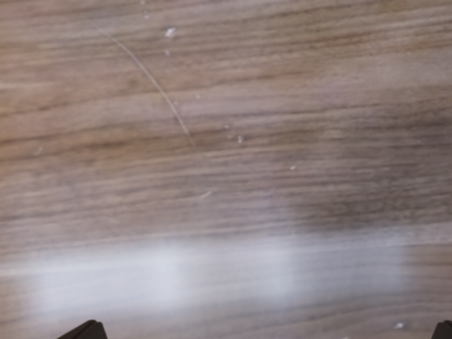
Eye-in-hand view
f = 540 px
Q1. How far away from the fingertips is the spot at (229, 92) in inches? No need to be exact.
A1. About 8 inches straight-line.

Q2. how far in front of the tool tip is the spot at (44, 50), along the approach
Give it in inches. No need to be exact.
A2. The spot at (44, 50) is 8 inches ahead.

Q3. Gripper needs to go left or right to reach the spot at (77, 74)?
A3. It's left for the spot at (77, 74).

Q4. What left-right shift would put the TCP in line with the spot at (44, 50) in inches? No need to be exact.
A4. Probably 5 inches to the left.

